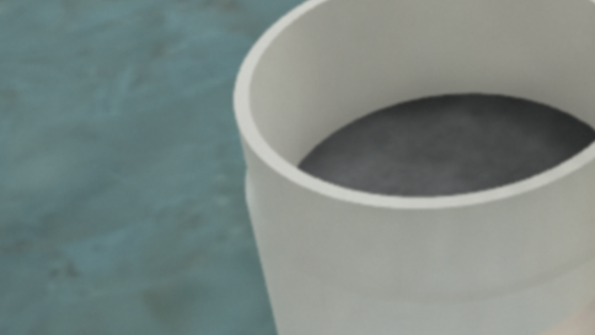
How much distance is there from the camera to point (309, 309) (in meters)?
0.181

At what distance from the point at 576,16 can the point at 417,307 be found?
5.0 cm

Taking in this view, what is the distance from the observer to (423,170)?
0.664 ft

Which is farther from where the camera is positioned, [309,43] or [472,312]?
[309,43]

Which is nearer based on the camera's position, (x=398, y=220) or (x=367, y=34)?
(x=398, y=220)

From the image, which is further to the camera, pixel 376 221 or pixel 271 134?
pixel 271 134

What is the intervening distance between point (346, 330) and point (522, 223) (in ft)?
0.093

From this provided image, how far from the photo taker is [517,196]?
160 mm

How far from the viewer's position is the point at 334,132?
210 millimetres

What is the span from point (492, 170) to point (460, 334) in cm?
3.6

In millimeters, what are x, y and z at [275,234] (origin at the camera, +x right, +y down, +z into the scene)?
(-3, 8, 181)

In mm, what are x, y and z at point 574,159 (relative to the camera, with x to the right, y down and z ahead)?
(32, -1, 163)

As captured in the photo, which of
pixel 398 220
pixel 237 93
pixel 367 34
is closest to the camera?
pixel 398 220

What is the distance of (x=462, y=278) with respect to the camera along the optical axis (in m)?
0.167

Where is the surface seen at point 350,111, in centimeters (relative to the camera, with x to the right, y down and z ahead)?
(0.8, -0.8, 21.0)

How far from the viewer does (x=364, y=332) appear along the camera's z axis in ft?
0.577

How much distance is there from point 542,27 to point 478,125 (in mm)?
18

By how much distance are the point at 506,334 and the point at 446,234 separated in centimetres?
1.8

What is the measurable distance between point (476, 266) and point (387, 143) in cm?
4.5

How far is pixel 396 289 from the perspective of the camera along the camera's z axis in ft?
0.558

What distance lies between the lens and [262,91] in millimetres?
191

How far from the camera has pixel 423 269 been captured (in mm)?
167

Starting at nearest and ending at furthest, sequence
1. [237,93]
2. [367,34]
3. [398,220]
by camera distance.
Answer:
[398,220], [237,93], [367,34]
